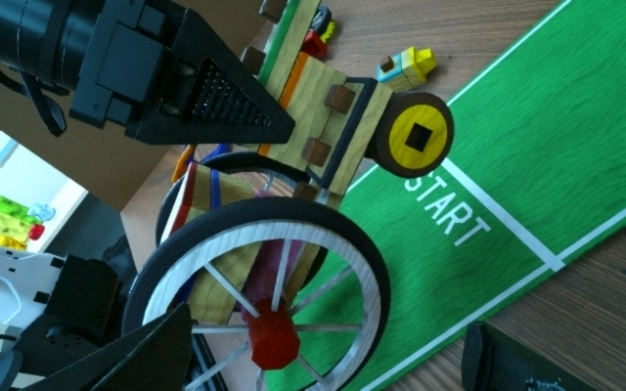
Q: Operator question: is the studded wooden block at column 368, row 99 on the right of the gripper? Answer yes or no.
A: Yes.
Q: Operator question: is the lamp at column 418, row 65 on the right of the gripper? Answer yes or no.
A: Yes.
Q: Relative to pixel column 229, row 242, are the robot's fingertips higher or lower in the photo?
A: Lower.
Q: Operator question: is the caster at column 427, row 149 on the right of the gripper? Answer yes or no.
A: Yes.
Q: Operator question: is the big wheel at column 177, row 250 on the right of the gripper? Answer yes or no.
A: No.
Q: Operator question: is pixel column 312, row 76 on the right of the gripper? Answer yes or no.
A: No.
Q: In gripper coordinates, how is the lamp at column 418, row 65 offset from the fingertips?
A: Right by 3.9 inches, up by 1.9 inches, forward by 14.4 inches.
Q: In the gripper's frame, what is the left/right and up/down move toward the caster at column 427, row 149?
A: Right by 2.3 inches, up by 0.4 inches.
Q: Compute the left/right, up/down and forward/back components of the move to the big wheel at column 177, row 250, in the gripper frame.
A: Left by 2.8 inches, down by 0.8 inches, forward by 2.9 inches.
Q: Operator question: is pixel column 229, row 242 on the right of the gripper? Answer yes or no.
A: No.
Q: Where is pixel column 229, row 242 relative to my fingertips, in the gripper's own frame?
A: Left by 1.8 inches, down by 0.7 inches, forward by 3.0 inches.
